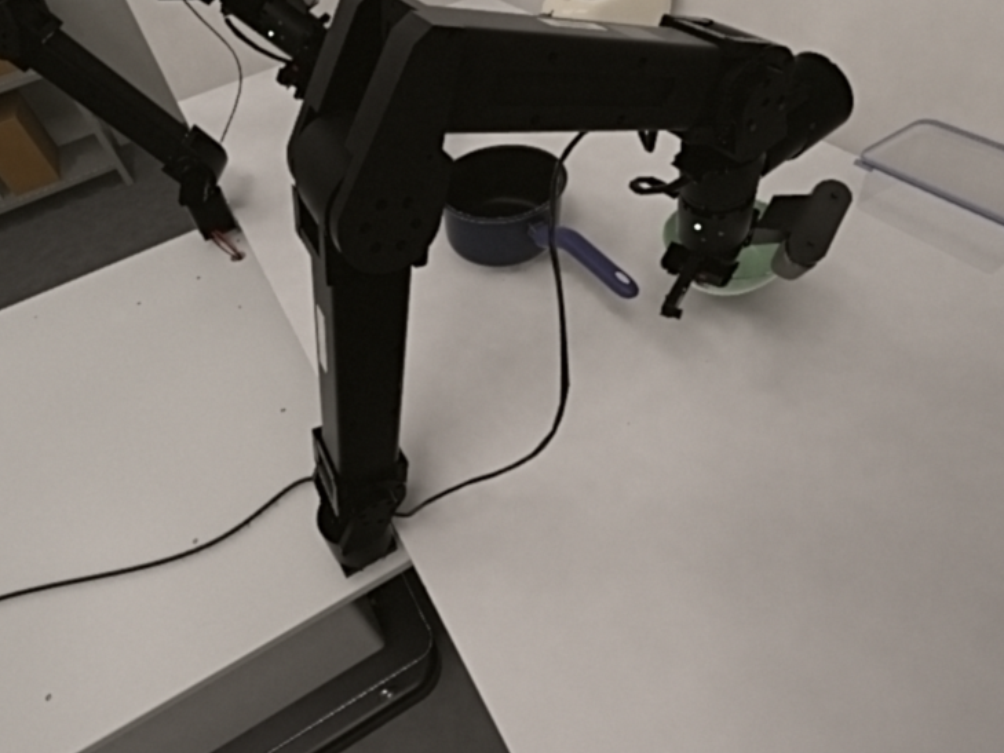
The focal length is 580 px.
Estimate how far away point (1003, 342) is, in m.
0.553
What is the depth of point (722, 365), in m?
0.585
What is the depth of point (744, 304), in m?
0.632
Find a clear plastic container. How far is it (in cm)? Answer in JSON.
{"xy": [935, 179], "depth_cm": 61.2}
